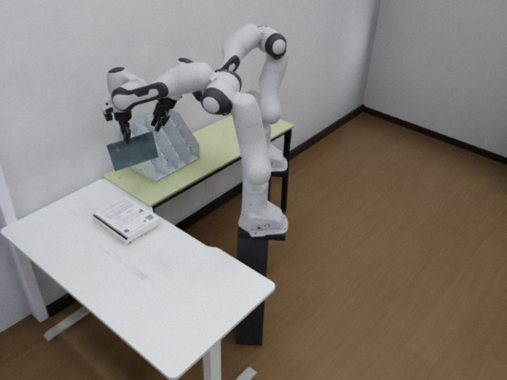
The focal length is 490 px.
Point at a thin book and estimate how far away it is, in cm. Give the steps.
Position in the image: (127, 155)
Edge pixels: (110, 158), (155, 144)
Span in the image = √((155 - 110)² + (158 - 144)²) = 47 px
Real span ≈ 20.8 cm
Depth = focal length · real span / span in the image = 490 · 20.8 / 47 = 216.9 cm
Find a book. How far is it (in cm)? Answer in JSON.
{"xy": [123, 238], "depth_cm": 218.4}
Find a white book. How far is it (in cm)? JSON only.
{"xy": [130, 221], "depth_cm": 225.7}
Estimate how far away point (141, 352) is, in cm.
175.0
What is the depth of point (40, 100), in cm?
218.3
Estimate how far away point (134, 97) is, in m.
1.902
